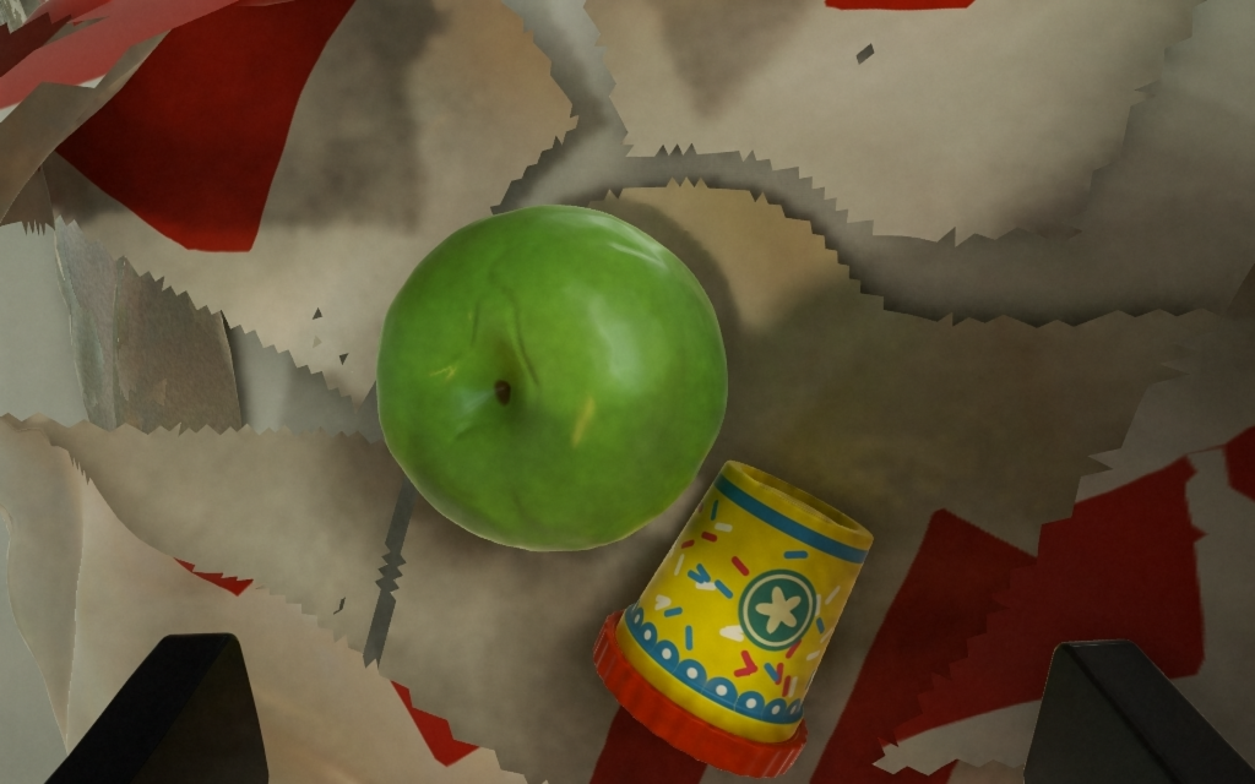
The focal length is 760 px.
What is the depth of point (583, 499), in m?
0.14
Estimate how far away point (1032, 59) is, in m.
0.14
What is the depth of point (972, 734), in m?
0.12
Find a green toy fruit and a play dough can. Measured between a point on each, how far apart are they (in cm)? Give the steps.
Green toy fruit: at (618, 397), depth: about 13.9 cm
Play dough can: at (758, 577), depth: about 15.8 cm
Gap across the image: about 4.7 cm
Depth gap = 15.8 - 13.9 = 1.9 cm
Straight-line distance = sqrt(gap across the image^2 + depth gap^2) = sqrt(4.7^2 + 1.9^2) = 5.1 cm
